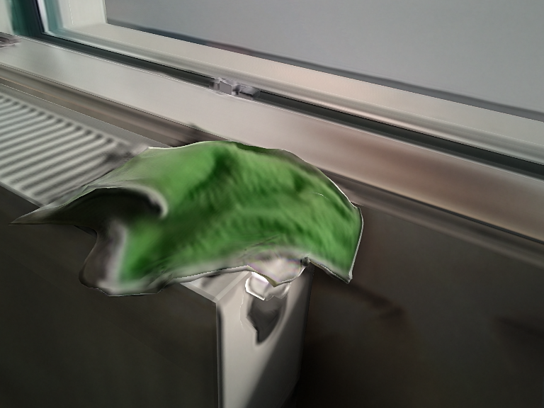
What's the distance from my viewpoint to the green cloth at pixel (278, 229)? Reply in plain English.
=> Looks like 25.6 cm.
I need to know which is nearer the camera, the point at (404, 286) or the point at (151, 219). Reply in plain English.
=> Closer: the point at (151, 219)
What's the distance to the point at (45, 108) from the camera position? Reply in plain English.
=> Maybe 39.8 cm.
ok so the point at (394, 257) and the point at (327, 130), which one is further away from the camera in this shot
Reply in plain English.
=> The point at (327, 130) lies farther out.
what is distance of the point at (358, 179) to the camera
Reply in plain English.
=> About 32.5 cm from the camera.
Is the point at (370, 164) less than 18 cm from the camera?
=> no
